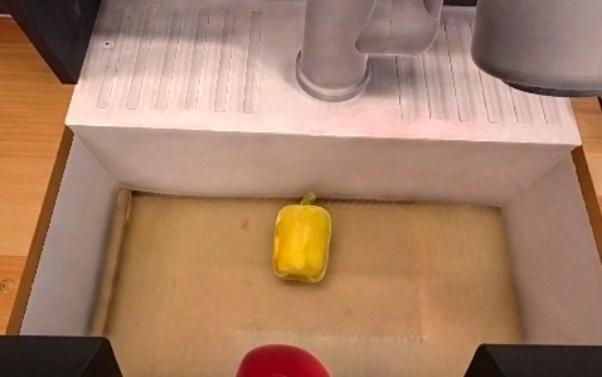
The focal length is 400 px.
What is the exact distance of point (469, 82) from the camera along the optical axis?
10.91 inches

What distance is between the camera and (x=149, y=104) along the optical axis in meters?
0.258

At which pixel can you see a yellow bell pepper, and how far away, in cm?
(302, 221), 28.6 cm

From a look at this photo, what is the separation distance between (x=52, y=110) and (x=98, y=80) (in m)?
0.035

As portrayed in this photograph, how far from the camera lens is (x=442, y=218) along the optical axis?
0.340 metres

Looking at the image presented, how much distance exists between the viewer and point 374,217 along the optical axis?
1.100 feet

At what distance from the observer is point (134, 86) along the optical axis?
262 mm

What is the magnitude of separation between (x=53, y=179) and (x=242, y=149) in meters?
0.116

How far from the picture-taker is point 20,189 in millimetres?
229

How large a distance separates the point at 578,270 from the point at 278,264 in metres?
0.192

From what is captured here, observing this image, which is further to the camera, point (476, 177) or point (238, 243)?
point (238, 243)

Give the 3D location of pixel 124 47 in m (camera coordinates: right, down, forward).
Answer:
(-0.121, -0.095, 0.277)

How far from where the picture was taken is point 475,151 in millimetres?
273

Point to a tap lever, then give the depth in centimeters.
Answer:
(422, 25), 22.3 centimeters

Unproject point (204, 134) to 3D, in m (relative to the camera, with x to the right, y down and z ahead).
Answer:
(-0.062, -0.034, 0.258)

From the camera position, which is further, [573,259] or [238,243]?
[238,243]

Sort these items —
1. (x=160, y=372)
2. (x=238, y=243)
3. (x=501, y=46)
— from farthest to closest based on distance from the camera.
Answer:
(x=238, y=243) > (x=160, y=372) > (x=501, y=46)

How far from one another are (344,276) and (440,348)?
0.281 ft

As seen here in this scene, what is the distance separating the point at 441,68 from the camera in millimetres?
281
